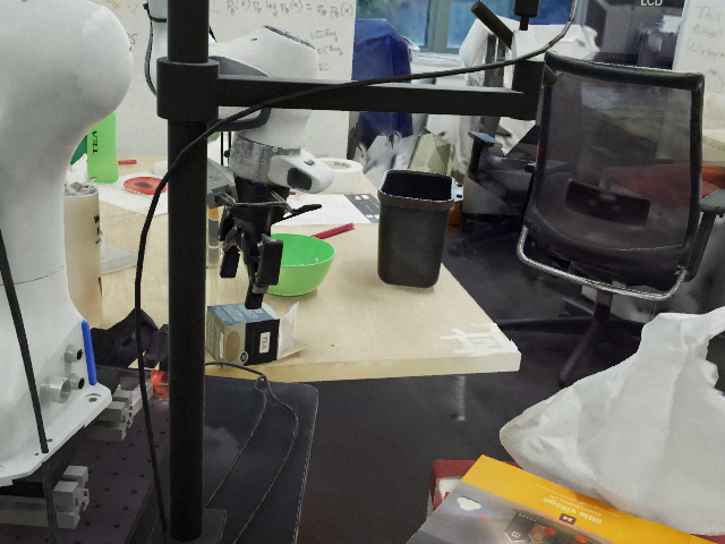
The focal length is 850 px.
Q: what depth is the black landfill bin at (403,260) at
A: Approximately 142.1 cm
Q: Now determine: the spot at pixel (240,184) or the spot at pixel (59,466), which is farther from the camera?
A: The spot at pixel (240,184)
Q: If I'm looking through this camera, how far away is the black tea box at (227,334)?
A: Approximately 111.5 cm
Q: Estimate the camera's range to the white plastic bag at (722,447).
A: Approximately 108.1 cm
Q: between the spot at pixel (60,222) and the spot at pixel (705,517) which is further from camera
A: The spot at pixel (705,517)
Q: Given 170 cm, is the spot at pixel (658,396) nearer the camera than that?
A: Yes
